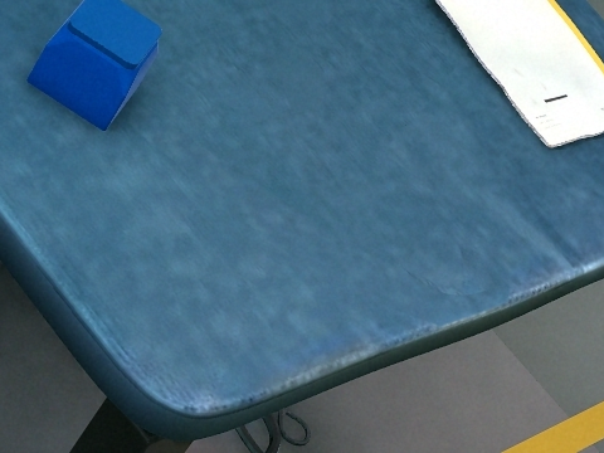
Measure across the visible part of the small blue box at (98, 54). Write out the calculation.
Physical span: about 8.3 cm
Edge pixels: (65, 106), (130, 6)
Span in the image = sqrt((130 - 65)^2 + (106 - 6)^2) = 119 px
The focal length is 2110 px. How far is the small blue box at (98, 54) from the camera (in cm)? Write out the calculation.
Distance from the camera = focal length * physical span / span in the image = 2110 * 8.3 / 119 = 147.2 cm
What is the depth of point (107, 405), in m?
1.838
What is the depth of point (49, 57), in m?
1.421
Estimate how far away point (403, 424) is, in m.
2.599
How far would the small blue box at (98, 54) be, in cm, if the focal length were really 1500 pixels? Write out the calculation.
Distance from the camera = focal length * physical span / span in the image = 1500 * 8.3 / 119 = 104.6 cm
